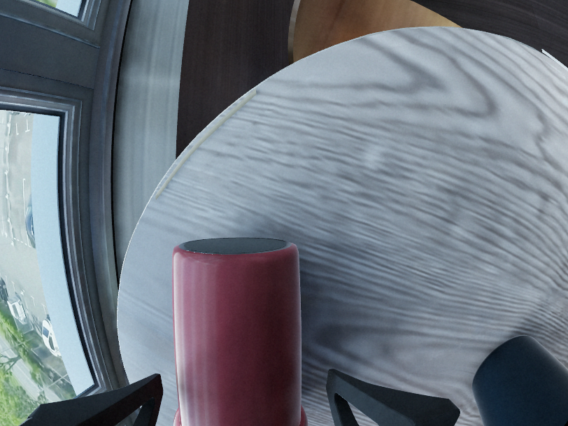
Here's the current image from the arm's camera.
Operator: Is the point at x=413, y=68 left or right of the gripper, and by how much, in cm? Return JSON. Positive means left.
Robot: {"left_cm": -9.8}
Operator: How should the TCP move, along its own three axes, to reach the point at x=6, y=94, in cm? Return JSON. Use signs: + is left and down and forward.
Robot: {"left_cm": 24.6, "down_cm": -20.4, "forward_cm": 6.8}
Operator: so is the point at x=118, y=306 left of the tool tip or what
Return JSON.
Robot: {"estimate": true}
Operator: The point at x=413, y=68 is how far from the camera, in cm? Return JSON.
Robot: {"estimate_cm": 12.4}
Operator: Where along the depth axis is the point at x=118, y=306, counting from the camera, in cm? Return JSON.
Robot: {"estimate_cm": 21.6}
